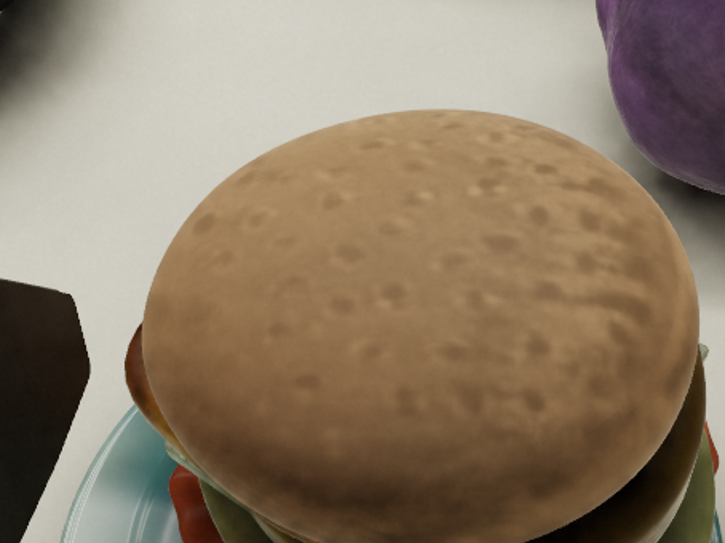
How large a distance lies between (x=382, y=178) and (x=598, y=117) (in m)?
0.127

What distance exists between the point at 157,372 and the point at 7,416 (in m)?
0.025

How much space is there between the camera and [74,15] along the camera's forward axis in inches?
10.62

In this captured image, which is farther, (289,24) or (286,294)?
(289,24)

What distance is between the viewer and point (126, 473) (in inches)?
6.36

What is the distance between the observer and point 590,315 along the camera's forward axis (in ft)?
0.341

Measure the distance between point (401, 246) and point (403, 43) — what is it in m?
0.156

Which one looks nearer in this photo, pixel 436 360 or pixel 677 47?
pixel 436 360

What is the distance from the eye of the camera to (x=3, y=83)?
24.9 centimetres

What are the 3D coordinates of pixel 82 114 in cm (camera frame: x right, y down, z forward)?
(-6.9, -3.9, 23.8)

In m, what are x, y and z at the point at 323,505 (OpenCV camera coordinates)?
(-0.004, 0.025, 0.101)

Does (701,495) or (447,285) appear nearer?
(447,285)

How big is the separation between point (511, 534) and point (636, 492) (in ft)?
0.066

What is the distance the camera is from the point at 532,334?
0.335ft

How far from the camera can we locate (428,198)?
113 millimetres

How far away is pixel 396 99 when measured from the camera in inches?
9.30

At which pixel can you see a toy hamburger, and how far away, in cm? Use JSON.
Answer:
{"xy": [433, 457], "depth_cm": 9.8}

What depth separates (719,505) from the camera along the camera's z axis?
157 millimetres
